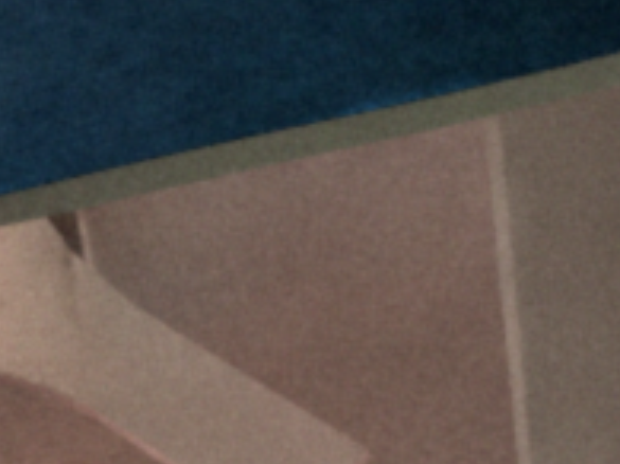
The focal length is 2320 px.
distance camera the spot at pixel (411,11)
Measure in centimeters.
Around 102.6 centimetres.
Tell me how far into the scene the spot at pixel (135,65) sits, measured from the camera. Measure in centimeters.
Around 102.5 centimetres.
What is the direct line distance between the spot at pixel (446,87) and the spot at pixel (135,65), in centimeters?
Around 13.9 centimetres.
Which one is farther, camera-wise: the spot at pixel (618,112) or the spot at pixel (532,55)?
The spot at pixel (618,112).
